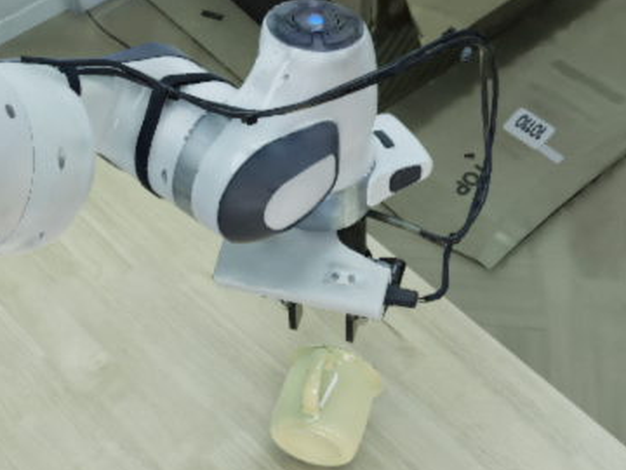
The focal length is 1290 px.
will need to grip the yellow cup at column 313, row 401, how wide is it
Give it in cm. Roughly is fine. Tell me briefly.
Something like 9 cm.
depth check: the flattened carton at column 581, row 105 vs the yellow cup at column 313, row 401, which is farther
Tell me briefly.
The flattened carton, it's more distant.
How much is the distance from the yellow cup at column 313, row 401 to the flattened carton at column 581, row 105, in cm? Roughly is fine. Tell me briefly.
My estimate is 152 cm.
